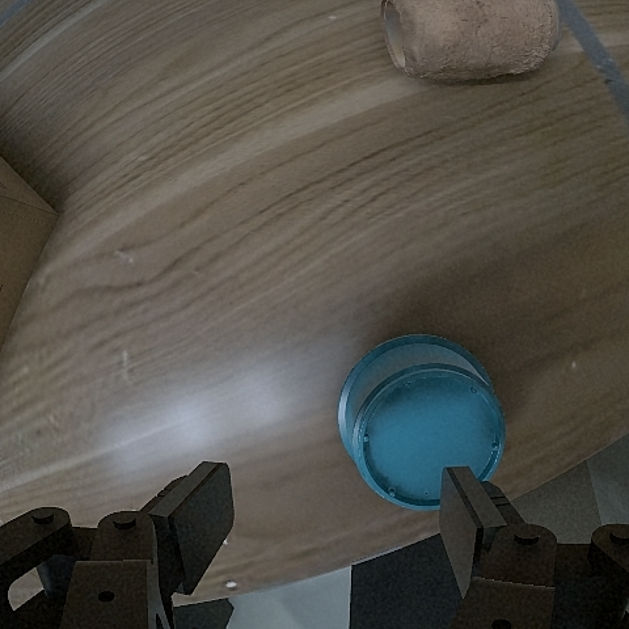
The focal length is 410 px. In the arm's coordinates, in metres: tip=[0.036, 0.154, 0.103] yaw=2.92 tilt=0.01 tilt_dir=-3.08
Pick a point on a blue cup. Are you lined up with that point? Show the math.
Blue cup: at (429, 417)
Going straight down, the gripper lands at: (344, 425)
Offset right in the picture ~ 0.034 m
Offset up in the picture ~ 0.014 m
Picture right, in the arm's axes = (cos(yaw), sin(yaw)) = (cos(2.92), sin(2.92)) = (-0.976, 0.220)
Picture up, in the arm's axes = (-sin(yaw), cos(yaw)) = (-0.220, -0.976)
Move = offset right * picture right + offset up * picture up = 0.034 * (-0.976, 0.220) + 0.014 * (-0.220, -0.976) = (-0.036, -0.006) m
Target = tip + move = (0.036, 0.154) + (-0.036, -0.006) = (0.000, 0.148) m
Distance to move = sqrt((-0.036)**2 + (-0.006)**2) = 0.036 m
Lined up (within 0.02 m)? 0.036 >= 0.02, so no
